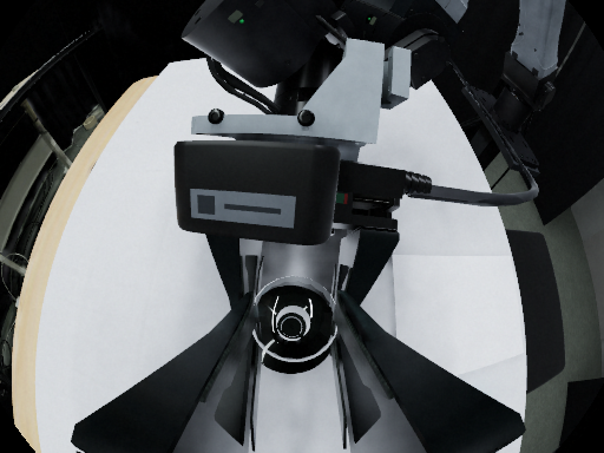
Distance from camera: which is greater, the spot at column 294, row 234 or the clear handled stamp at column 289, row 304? The clear handled stamp at column 289, row 304.
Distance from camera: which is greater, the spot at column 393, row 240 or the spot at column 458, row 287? The spot at column 458, row 287.
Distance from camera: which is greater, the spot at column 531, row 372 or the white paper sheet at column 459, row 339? The spot at column 531, row 372.
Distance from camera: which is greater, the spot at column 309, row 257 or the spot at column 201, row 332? The spot at column 309, row 257.
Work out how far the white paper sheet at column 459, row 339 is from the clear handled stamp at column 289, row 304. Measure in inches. I get 6.4 inches.
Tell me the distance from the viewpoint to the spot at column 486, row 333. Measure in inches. 6.0 inches.
